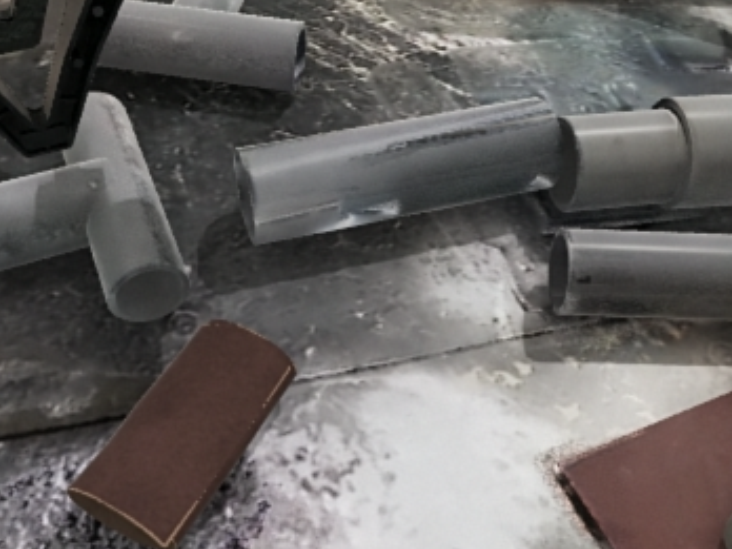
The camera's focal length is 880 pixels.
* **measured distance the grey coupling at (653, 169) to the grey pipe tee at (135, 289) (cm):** 17.1
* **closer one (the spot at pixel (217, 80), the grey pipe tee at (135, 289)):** grey pipe tee at (135, 289)
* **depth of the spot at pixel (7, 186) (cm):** 26.9
